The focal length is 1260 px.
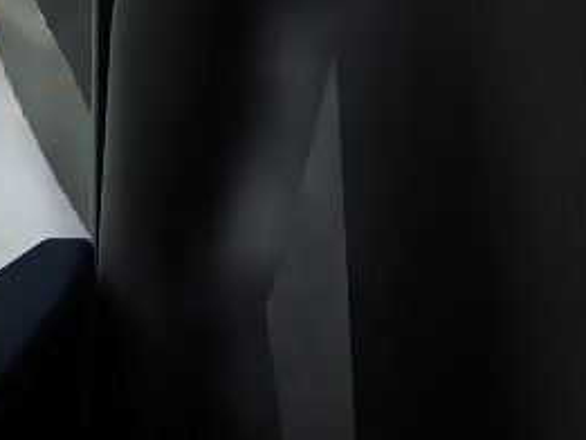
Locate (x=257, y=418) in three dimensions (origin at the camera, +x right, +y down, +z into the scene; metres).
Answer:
(-0.002, 0.013, 0.082)

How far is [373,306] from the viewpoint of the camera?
82 millimetres

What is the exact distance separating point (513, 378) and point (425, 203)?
1.4 centimetres

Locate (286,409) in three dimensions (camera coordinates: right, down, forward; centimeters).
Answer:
(0.0, 1.2, 8.1)

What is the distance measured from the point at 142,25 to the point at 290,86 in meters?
0.017

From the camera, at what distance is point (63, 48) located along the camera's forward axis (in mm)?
319

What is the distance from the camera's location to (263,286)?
0.269 ft

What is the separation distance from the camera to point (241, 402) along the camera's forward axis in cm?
8.2

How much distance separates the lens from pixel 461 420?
0.276 ft

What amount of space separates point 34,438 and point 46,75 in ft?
0.390

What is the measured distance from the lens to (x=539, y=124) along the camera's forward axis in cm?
8.7

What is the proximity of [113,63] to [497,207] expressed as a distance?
0.033 metres

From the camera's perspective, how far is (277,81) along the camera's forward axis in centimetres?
8.2

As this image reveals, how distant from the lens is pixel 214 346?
0.273 feet

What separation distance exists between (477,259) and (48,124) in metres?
0.124

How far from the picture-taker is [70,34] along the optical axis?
0.319m

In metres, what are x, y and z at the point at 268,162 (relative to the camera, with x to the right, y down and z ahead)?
(-0.002, -0.004, 0.082)
